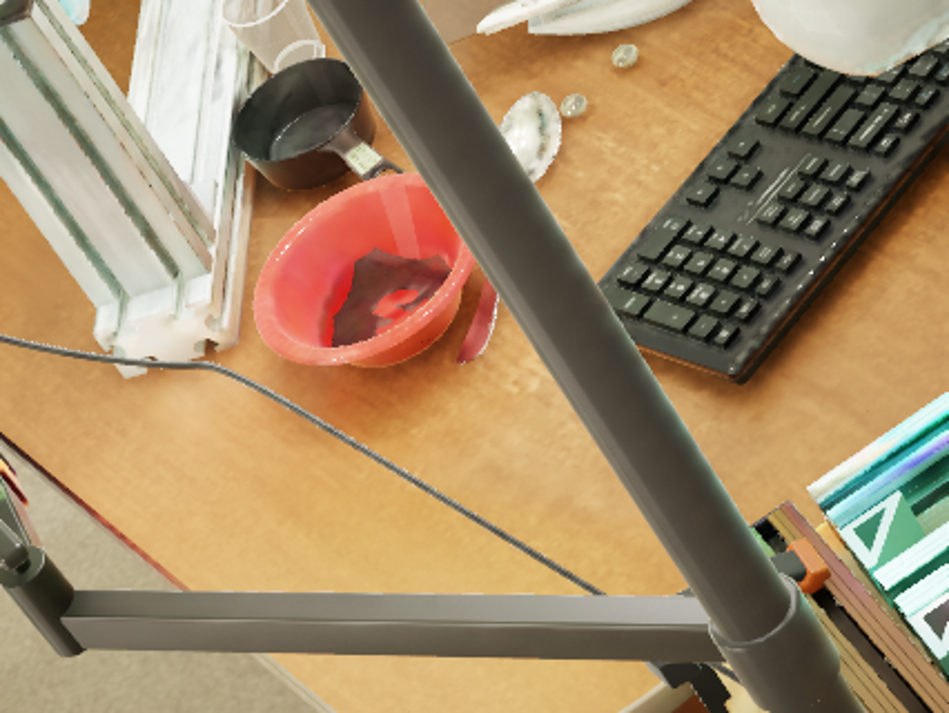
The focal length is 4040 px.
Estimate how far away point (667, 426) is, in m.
1.584
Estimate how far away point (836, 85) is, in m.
2.327
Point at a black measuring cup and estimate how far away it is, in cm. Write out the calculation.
Pixel: (299, 125)
Edges: (255, 166), (371, 107)
Size in pixels = sqrt((371 - 255)**2 + (166 - 107)**2) = 130 px
True size ~ 8.1 cm
Depth = focal length * true size / size in pixels = 4040 * 8.1 / 130 = 251.7 cm
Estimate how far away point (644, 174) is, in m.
2.379
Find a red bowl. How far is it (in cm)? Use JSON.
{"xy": [411, 259], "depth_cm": 241.0}
